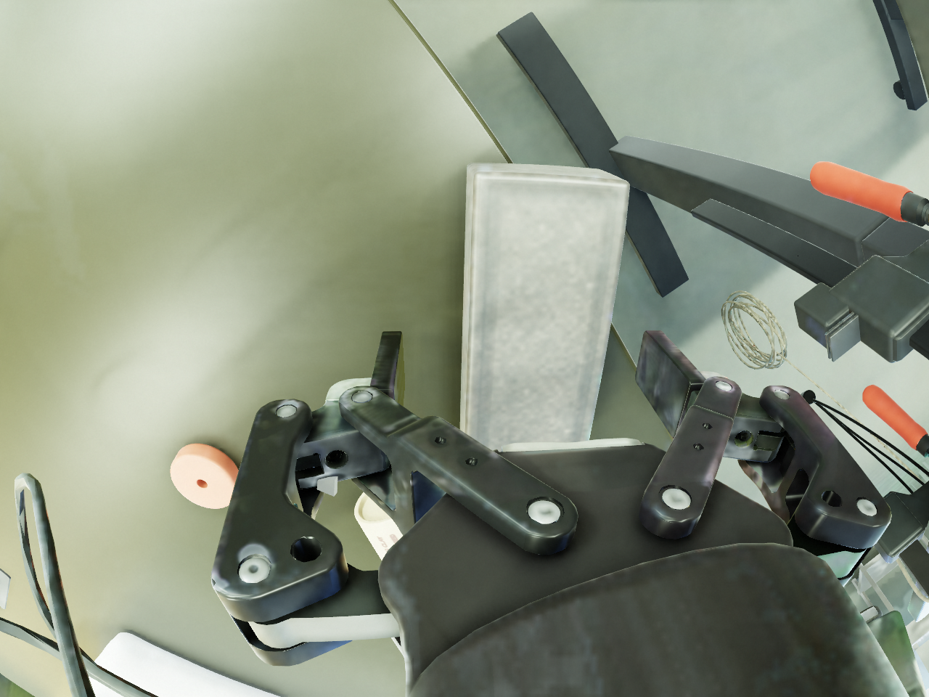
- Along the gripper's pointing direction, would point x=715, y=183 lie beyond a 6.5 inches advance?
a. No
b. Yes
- b. Yes
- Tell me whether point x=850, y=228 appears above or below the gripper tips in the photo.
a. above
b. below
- a. above
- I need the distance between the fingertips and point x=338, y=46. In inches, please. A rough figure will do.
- 5 inches
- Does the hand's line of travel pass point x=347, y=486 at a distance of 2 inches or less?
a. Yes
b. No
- b. No
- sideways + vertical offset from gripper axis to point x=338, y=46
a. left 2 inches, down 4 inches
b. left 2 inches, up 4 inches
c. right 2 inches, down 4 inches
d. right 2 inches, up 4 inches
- b. left 2 inches, up 4 inches
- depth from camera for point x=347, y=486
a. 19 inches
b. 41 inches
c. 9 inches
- c. 9 inches
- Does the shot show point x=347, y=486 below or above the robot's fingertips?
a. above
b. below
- b. below
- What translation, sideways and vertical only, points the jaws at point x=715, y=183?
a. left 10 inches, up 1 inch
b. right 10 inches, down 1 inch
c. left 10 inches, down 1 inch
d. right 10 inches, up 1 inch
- d. right 10 inches, up 1 inch
